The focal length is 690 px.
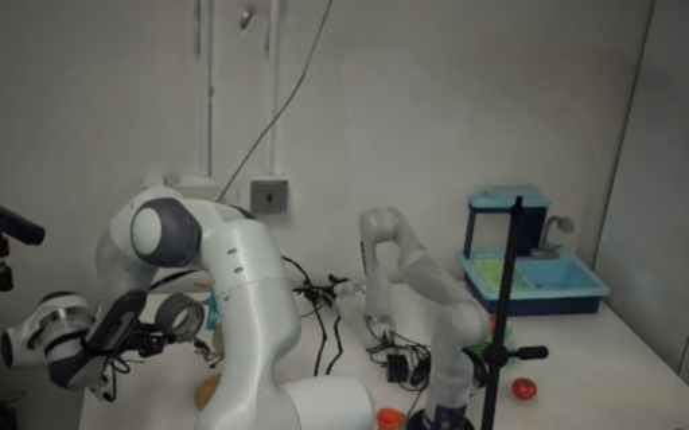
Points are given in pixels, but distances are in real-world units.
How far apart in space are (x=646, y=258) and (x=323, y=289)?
3.186 feet

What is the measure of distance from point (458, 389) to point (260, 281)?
717 mm

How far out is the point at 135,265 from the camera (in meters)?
1.138

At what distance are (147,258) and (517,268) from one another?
4.693 feet

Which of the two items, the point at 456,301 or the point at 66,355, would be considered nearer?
the point at 66,355

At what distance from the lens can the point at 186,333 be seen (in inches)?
61.75

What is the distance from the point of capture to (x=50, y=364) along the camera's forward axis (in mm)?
1218

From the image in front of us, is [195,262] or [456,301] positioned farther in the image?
[456,301]

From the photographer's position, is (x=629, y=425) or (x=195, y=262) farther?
(x=629, y=425)

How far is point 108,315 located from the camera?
3.808ft

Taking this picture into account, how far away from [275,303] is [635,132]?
1.519 m

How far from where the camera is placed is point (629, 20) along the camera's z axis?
2051 mm

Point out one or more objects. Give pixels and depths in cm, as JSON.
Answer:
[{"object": "plug adapter", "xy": [401, 360], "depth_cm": 178.0}, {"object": "red cup", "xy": [390, 421], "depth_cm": 163.3}, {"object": "grey tape roll", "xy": [193, 316], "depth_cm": 158.7}, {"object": "red toy tomato", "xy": [529, 389], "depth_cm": 173.0}]

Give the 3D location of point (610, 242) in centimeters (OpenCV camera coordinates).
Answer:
(85.3, 8.9, 222.9)

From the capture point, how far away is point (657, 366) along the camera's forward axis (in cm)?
194.7

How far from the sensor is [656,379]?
74.37 inches

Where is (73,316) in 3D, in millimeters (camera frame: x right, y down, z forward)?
(-488, 183, 1250)

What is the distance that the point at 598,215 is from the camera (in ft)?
7.466
